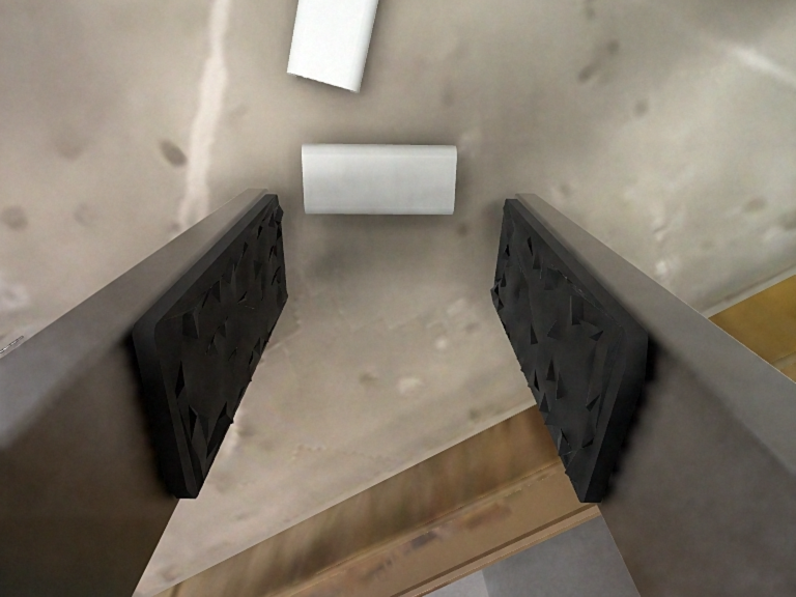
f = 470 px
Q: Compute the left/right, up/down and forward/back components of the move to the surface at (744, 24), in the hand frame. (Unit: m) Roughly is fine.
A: 0.07 metres right, 0.04 metres up, 0.02 metres forward.
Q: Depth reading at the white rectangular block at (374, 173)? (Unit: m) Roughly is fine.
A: Around 0.10 metres.
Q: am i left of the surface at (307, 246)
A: Nope.
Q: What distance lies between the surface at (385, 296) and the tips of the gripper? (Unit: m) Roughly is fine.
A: Around 0.02 metres.
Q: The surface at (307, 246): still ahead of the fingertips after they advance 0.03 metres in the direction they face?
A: Nope.
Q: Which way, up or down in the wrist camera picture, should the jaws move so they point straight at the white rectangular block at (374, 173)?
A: Up.
